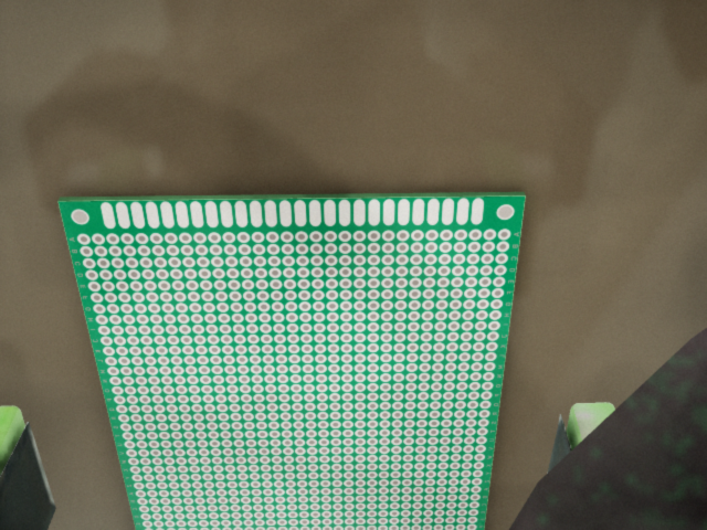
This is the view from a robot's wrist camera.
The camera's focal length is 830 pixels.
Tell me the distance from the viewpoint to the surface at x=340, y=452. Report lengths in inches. about 6.9 inches
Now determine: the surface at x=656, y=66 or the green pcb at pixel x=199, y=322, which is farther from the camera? the green pcb at pixel x=199, y=322
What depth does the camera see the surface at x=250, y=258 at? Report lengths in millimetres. about 148 millimetres
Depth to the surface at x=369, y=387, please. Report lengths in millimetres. about 166 millimetres
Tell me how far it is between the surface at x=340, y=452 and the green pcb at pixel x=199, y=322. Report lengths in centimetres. about 4.4 centimetres
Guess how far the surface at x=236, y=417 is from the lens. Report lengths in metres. about 0.170 metres
